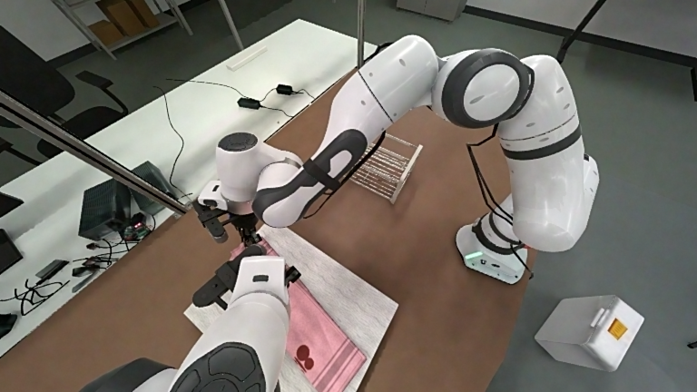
**Question:** Depth to the rack at x=408, y=168, please.
**Answer:** Around 72.4 centimetres.

**Question:** distance from camera to the board at x=329, y=283?
**Answer:** I'd say 64.6 centimetres.

**Question:** The white case at x=603, y=334 is how far from the camera?
**Answer:** It's 97.2 centimetres away.

**Question:** Now determine: the spot at pixel x=47, y=151 or the spot at pixel x=530, y=249, which is farther from the camera?
**Answer:** The spot at pixel x=47, y=151, I'd say.

**Question:** I'd like the distance from the camera to the spot at pixel x=7, y=240.
**Answer:** The spot at pixel x=7, y=240 sits about 80.2 centimetres away.

**Question:** Distance of the spot at pixel x=419, y=320 from the lens?
**Answer:** The depth is 65.8 centimetres.

**Question:** Tell me the distance between the camera and the spot at pixel x=232, y=216.
**Answer:** That's 51.6 centimetres.

